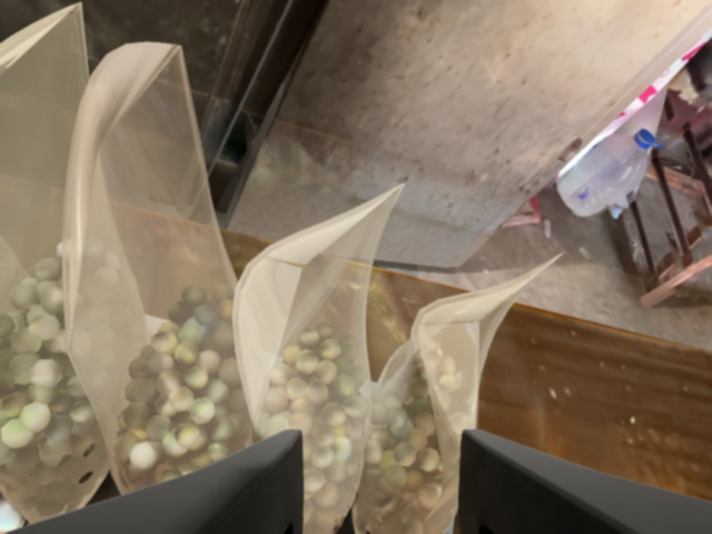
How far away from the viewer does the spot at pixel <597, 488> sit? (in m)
0.051 metres
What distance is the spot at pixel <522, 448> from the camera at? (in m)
0.072 metres
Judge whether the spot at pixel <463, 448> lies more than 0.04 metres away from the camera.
yes
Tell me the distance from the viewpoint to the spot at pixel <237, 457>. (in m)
0.066 metres
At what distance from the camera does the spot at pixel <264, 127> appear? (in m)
0.954 metres
